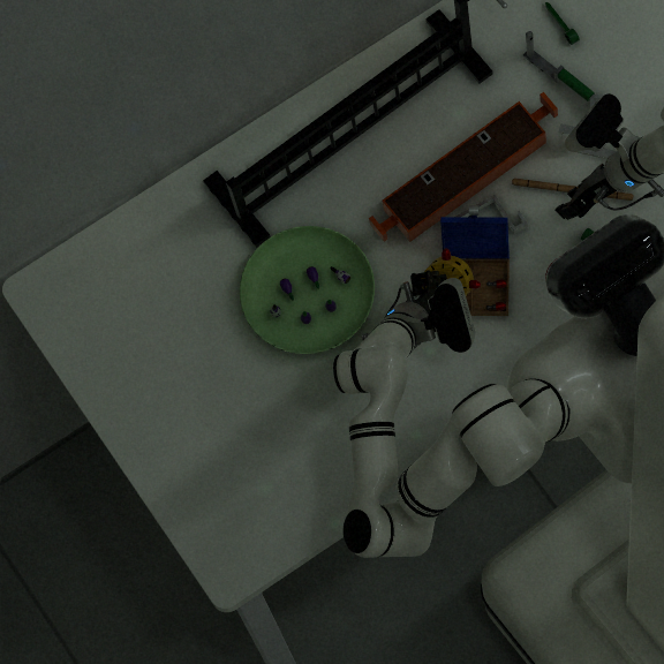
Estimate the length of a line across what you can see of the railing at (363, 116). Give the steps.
True span ≈ 44.0 cm
Edges: (229, 214), (471, 38)
Span in pixels = √((471 - 229)² + (214 - 38)²) = 299 px
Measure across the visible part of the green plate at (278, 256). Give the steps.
True span ≈ 19.5 cm
Edges: (239, 289), (374, 289)
Span in pixels = 374 - 239 = 135 px
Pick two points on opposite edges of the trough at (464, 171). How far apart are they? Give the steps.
True span ≈ 32.7 cm
Edges: (378, 234), (555, 105)
Span in pixels = √((555 - 378)² + (234 - 105)²) = 219 px
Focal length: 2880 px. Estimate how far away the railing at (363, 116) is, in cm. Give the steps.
Distance from the camera = focal length × true span / span in pixels = 2880 × 44.0 / 299 = 423.8 cm
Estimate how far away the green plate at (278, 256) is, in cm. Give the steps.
Distance from the camera = focal length × true span / span in pixels = 2880 × 19.5 / 135 = 416.0 cm
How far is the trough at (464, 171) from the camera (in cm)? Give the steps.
Distance from the camera = focal length × true span / span in pixels = 2880 × 32.7 / 219 = 430.0 cm
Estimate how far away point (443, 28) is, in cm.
416.6
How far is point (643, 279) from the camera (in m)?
3.574
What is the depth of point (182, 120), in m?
4.135
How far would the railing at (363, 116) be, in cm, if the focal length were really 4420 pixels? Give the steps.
Distance from the camera = focal length × true span / span in pixels = 4420 × 44.0 / 299 = 650.4 cm
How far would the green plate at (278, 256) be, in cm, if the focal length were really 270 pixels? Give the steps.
Distance from the camera = focal length × true span / span in pixels = 270 × 19.5 / 135 = 39.0 cm
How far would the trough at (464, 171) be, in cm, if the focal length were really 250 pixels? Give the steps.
Distance from the camera = focal length × true span / span in pixels = 250 × 32.7 / 219 = 37.3 cm
